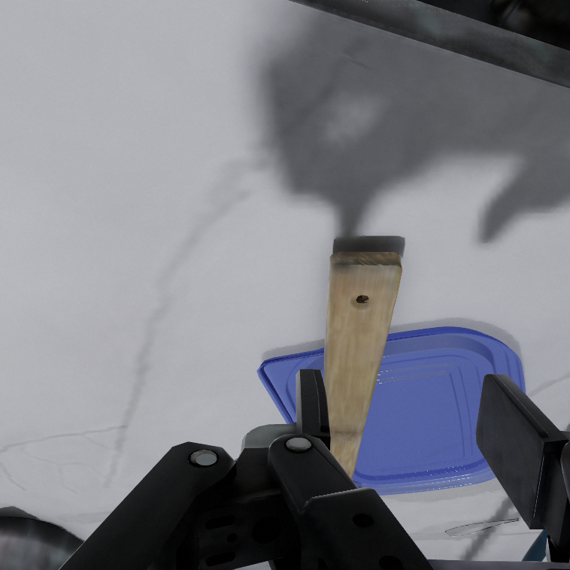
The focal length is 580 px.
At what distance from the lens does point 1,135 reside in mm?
191

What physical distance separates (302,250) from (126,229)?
0.222 feet

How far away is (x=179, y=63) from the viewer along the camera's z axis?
0.566ft

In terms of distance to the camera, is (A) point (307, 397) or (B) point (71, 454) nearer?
(A) point (307, 397)

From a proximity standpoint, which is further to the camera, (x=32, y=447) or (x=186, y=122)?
(x=32, y=447)

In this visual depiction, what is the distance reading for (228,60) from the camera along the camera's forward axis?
0.172 m

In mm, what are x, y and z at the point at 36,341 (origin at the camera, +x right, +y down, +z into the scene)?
(-117, 27, 274)

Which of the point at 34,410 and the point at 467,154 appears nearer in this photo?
the point at 467,154

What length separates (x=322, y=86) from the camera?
0.583ft

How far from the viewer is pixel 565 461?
4.46 inches

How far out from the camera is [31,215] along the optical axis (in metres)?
0.217

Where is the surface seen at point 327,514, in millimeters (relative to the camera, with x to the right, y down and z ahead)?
(6, 34, 87)

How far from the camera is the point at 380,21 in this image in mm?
166

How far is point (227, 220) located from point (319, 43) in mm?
74

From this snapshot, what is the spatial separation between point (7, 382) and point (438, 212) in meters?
0.230

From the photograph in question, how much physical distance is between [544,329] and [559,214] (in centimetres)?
7.0

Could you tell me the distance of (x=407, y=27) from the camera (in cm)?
16.9

